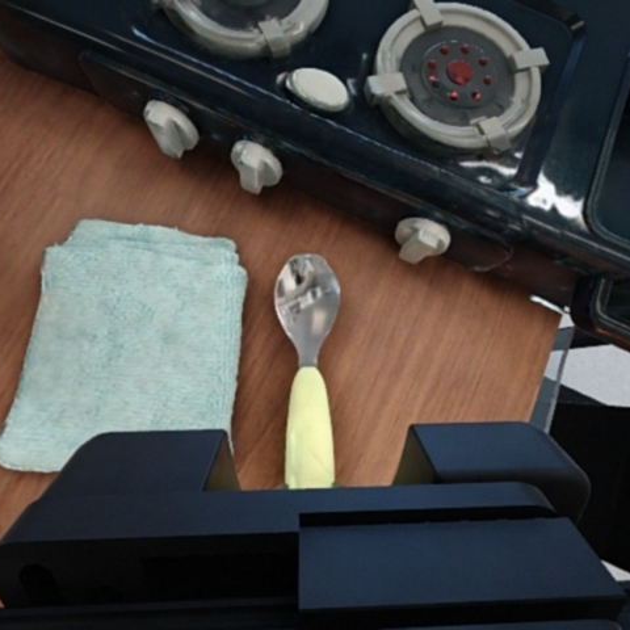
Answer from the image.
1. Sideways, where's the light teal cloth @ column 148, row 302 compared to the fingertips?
Maybe 7.6 centimeters to the left.
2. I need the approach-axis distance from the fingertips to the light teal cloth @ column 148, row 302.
It's 5.4 centimeters.
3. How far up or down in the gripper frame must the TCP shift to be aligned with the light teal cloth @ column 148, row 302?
Just 6.7 centimeters up.
